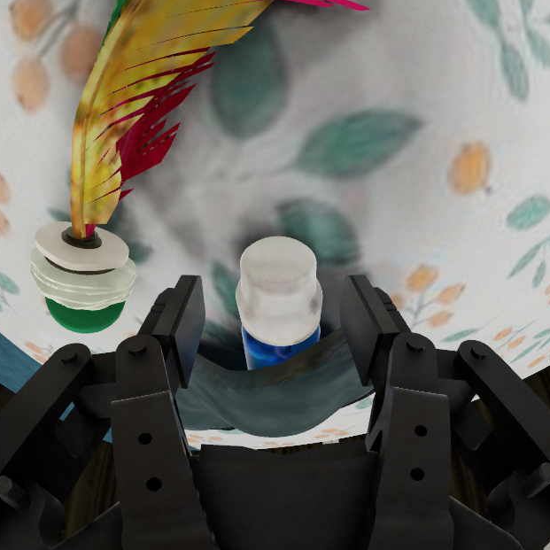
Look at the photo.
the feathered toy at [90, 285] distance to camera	0.086 m
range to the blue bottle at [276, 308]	0.104 m
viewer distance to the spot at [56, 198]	0.102 m
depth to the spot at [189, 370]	0.091 m
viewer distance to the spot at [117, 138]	0.064 m
